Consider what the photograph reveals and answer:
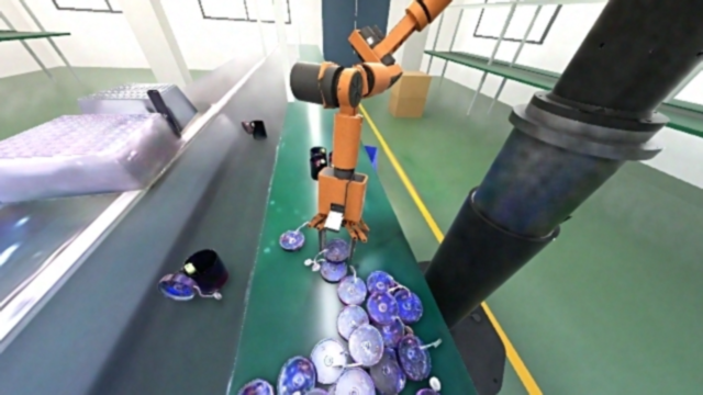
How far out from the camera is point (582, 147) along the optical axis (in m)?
0.241

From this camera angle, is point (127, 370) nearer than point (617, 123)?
No

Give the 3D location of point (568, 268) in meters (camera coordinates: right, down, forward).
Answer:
(1.530, 0.500, 1.439)

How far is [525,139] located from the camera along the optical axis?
29.7 centimetres

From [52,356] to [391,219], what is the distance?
702 millimetres

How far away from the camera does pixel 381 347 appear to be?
35.1cm

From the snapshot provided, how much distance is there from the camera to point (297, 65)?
293mm

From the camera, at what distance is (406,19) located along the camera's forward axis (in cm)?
47.0

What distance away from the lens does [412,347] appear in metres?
0.357

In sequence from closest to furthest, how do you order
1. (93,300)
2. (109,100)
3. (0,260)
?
1. (93,300)
2. (0,260)
3. (109,100)

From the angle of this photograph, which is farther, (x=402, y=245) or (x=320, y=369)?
(x=402, y=245)

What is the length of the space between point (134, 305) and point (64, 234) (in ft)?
1.091

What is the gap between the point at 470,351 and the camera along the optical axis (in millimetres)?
708

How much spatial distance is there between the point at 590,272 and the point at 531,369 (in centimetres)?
94.9

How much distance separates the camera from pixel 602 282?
4.493 feet

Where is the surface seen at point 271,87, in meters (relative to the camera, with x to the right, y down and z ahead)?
(-0.653, -0.905, 1.673)

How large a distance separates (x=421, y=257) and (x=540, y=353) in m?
0.729

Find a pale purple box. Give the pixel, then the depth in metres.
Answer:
(43, 170), 0.557 metres
